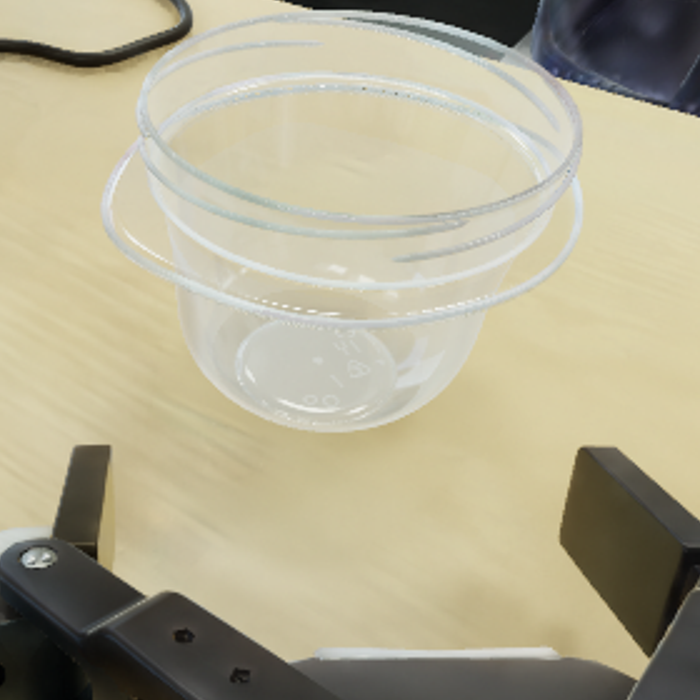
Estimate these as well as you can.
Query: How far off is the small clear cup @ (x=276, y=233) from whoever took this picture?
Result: 15.0 cm
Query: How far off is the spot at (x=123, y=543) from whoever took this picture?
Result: 17.6 cm
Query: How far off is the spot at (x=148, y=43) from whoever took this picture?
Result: 35.3 cm
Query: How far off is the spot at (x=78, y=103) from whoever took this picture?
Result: 32.1 cm
